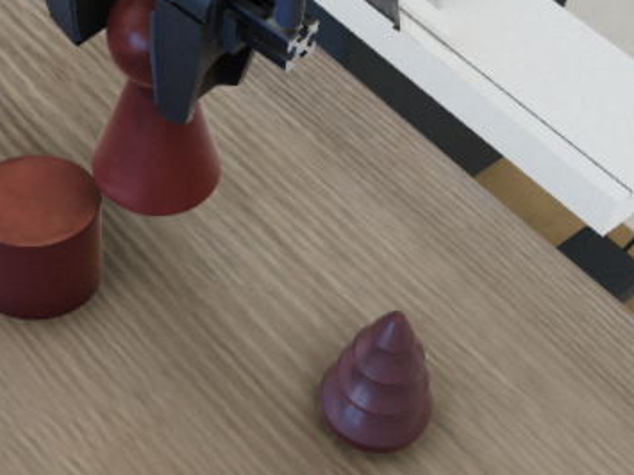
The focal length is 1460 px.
* **the purple tiered tree width, estimated:** 1.4 inches
